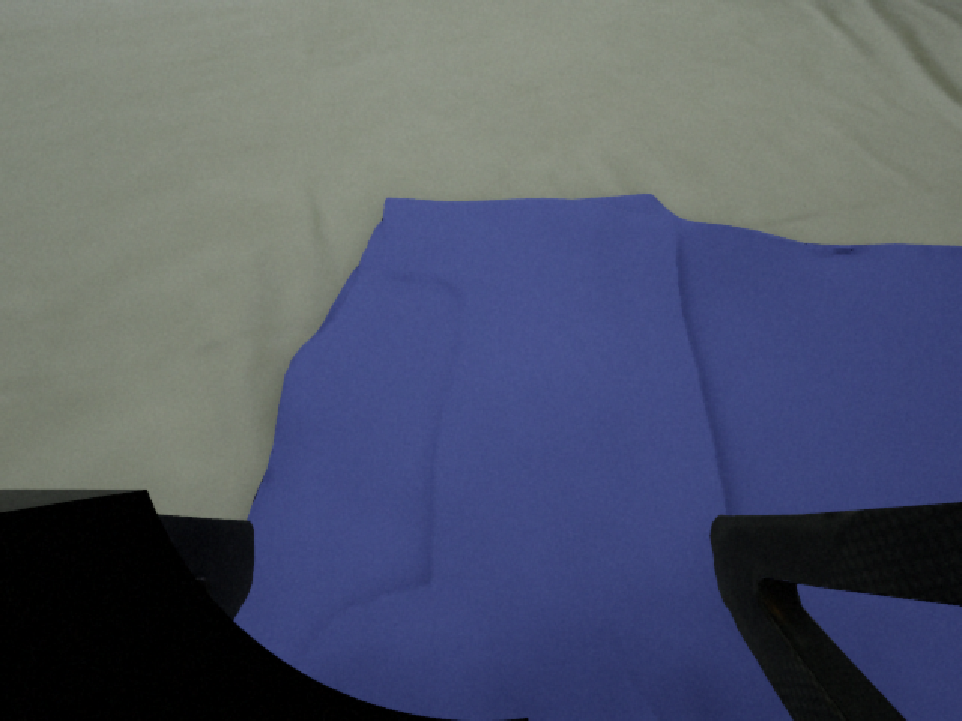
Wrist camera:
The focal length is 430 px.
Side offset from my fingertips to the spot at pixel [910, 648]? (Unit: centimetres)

12.7 cm to the right

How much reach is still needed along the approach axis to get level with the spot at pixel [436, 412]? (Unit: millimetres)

81 mm

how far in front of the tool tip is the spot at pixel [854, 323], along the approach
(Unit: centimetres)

12.3 cm

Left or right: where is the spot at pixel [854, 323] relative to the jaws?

right

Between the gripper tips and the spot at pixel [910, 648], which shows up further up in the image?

the gripper tips

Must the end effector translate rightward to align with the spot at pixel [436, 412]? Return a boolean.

false

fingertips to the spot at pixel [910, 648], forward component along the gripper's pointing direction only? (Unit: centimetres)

4.0 cm

